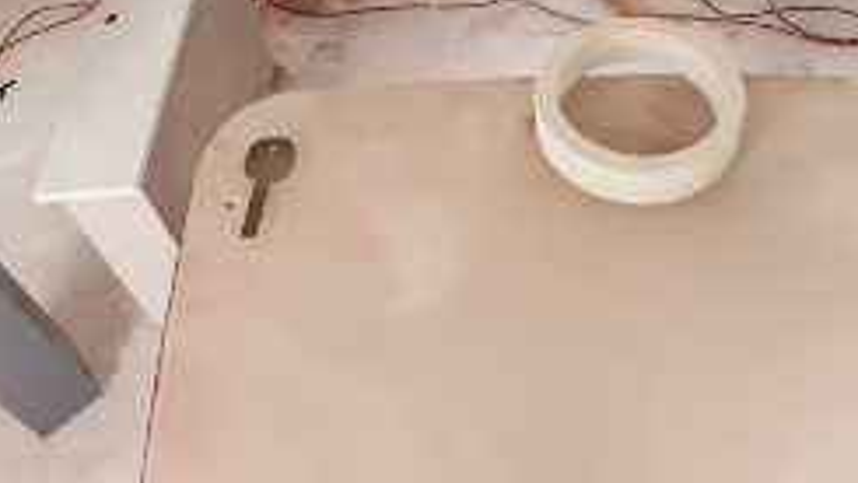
depth of the cream masking tape roll @ (716, 78) (cm) = 41.1
the cream masking tape roll @ (716, 78) - width (cm) = 9.0
